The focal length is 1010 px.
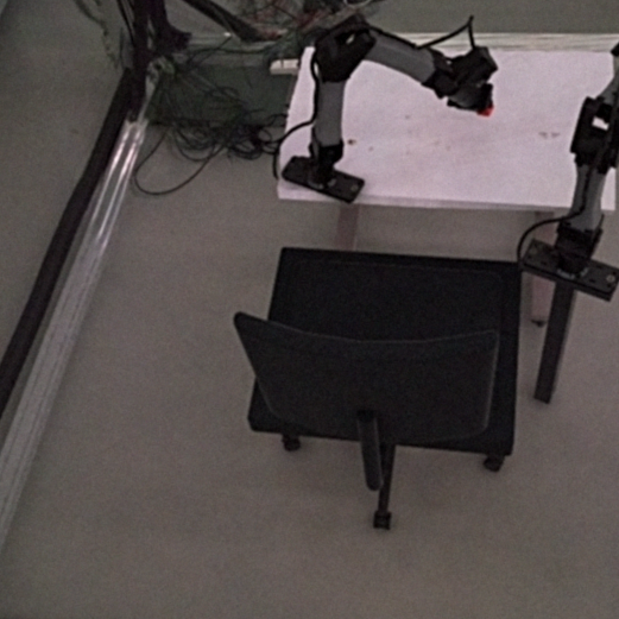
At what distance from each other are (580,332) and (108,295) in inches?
54.49

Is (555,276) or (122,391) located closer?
(555,276)

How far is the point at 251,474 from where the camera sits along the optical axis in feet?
8.78

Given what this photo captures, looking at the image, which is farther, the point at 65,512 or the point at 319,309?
the point at 65,512

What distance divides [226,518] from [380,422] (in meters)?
0.81

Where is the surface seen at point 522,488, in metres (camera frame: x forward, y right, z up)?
(2.585, 0.544, -0.459)

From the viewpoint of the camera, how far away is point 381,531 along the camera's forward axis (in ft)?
8.39

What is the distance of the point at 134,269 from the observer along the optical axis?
308.5cm

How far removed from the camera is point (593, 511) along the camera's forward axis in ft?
8.32

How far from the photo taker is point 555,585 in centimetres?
244.5

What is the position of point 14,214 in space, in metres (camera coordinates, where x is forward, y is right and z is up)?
(3.252, -0.957, 0.309)

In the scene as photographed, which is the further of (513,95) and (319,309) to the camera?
(513,95)

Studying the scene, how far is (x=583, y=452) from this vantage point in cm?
262.5

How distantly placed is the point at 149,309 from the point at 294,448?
0.65 meters

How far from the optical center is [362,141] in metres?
2.50

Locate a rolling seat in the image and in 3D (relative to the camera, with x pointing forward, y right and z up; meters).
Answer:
[386, 366], at (1.713, 0.131, -0.097)

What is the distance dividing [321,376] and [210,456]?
1.00 metres

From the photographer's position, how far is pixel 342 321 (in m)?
2.35
